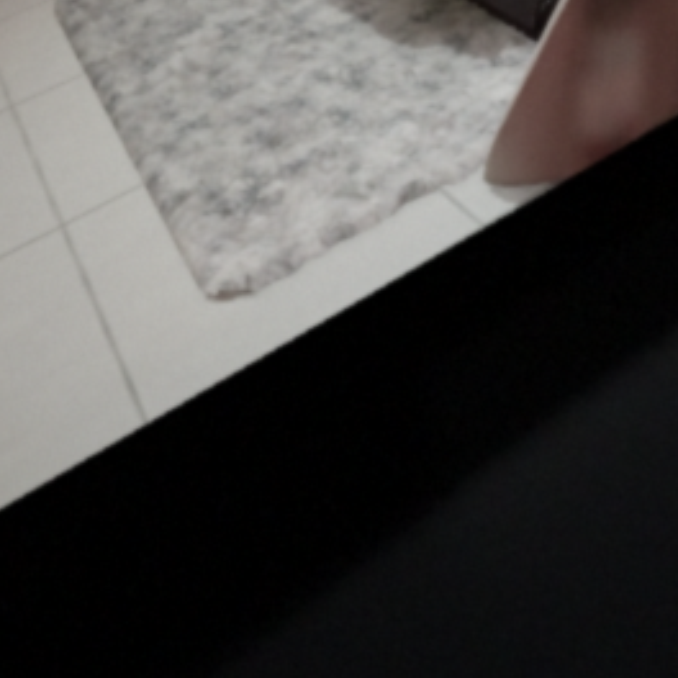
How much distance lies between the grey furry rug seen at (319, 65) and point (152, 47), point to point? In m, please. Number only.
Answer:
0.51
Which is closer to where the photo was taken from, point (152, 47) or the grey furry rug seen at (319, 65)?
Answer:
grey furry rug seen at (319, 65)
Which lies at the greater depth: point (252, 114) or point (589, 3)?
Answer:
point (252, 114)
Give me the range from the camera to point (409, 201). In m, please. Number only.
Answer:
1.01
